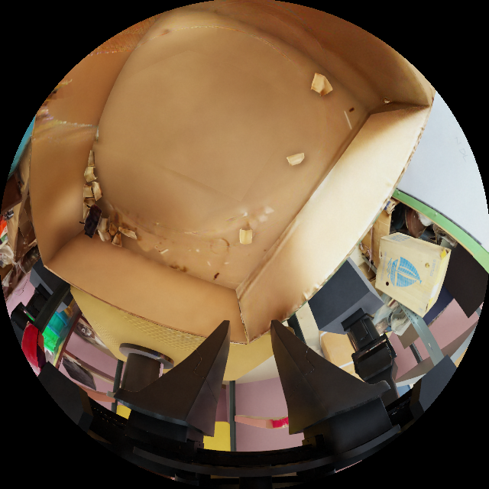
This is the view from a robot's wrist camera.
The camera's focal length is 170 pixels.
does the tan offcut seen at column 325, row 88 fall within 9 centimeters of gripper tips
No.
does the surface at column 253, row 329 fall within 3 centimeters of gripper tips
No.
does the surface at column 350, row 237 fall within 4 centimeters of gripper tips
No.
